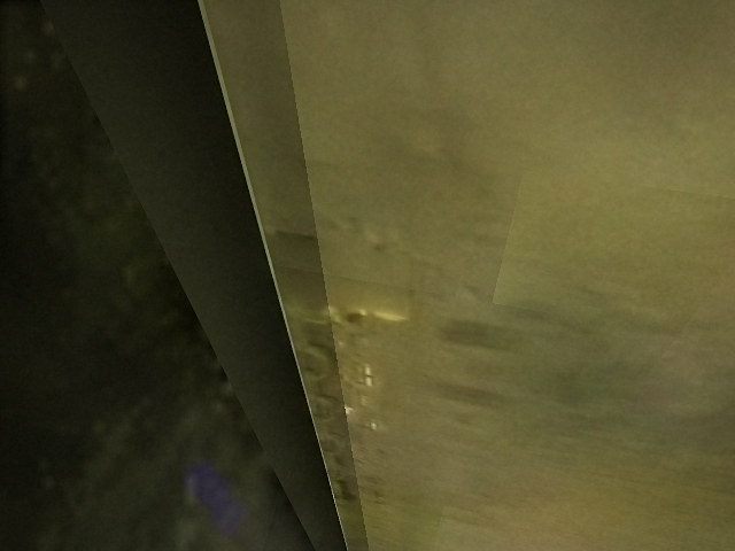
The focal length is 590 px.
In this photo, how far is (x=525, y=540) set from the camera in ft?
1.015

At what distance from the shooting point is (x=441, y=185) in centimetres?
12.0

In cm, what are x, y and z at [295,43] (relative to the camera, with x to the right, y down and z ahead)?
(-1.2, -4.0, 10.1)

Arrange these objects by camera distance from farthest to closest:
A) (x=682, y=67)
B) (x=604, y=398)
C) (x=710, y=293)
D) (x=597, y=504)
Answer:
(x=597, y=504) → (x=604, y=398) → (x=710, y=293) → (x=682, y=67)

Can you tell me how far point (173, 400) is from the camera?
0.183 m

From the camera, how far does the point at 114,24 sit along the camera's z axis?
0.105m

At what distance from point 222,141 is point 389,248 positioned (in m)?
0.045

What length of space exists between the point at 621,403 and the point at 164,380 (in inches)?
5.32

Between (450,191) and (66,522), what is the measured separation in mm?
117

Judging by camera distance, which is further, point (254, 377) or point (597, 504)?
point (597, 504)

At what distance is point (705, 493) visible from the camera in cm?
20.9

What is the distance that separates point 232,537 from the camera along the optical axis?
0.860 feet

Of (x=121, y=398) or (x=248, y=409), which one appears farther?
(x=248, y=409)

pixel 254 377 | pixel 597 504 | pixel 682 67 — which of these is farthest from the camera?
pixel 597 504

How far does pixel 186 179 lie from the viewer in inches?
5.31

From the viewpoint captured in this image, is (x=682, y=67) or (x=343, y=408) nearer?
(x=682, y=67)

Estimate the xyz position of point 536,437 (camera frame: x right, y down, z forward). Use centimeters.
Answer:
(5.9, 5.7, 20.5)

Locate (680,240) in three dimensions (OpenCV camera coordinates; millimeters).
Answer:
(62, -7, 117)

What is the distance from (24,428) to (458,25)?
113mm

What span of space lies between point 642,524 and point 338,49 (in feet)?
0.788

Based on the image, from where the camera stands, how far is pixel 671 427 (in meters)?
0.177

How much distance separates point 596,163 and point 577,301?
4.3 centimetres

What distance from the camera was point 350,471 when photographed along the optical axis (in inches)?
11.19
